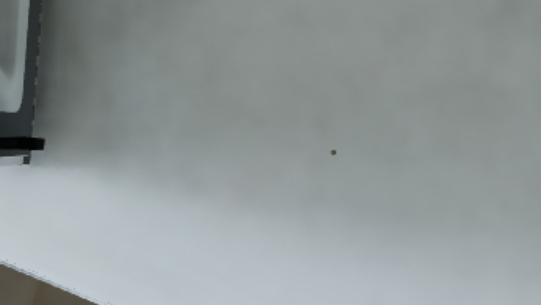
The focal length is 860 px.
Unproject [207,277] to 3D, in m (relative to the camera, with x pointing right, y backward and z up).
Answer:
(-0.035, -0.462, -0.068)

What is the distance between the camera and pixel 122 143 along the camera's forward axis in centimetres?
46.3

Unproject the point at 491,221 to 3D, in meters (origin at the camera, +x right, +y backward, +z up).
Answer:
(0.116, -0.454, -0.036)

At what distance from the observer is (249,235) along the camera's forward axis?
18.11 inches

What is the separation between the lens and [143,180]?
1.517 feet

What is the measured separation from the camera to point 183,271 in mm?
462

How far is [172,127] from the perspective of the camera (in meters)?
0.461

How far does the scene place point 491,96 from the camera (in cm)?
45.3

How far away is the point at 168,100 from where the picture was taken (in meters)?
0.461

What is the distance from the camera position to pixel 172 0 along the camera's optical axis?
460mm

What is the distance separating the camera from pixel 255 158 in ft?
1.507

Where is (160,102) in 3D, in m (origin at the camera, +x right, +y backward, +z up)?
(-0.060, -0.461, 0.027)
